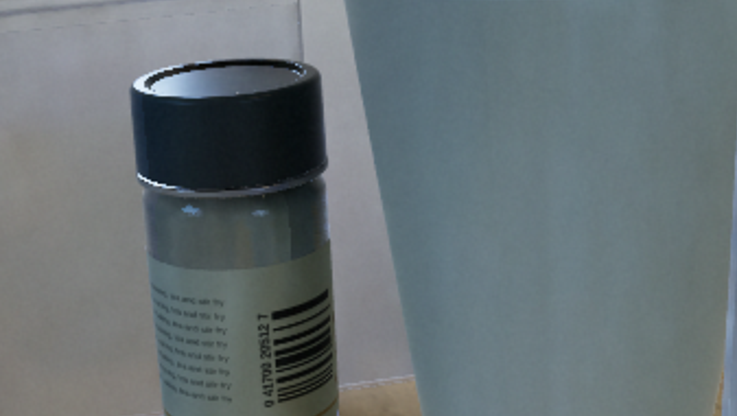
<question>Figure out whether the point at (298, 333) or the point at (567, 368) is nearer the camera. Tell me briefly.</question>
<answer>The point at (567, 368), it seems.</answer>
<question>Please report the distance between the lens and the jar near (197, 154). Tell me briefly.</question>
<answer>The jar near (197, 154) sits about 289 millimetres away.</answer>
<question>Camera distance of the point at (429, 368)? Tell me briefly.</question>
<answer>Roughly 285 millimetres from the viewpoint.</answer>
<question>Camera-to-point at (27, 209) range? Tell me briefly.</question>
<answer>The point at (27, 209) sits about 1353 millimetres away.</answer>
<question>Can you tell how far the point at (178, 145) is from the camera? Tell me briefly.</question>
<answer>Approximately 290 millimetres.</answer>
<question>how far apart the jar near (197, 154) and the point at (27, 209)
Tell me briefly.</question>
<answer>1108 millimetres</answer>
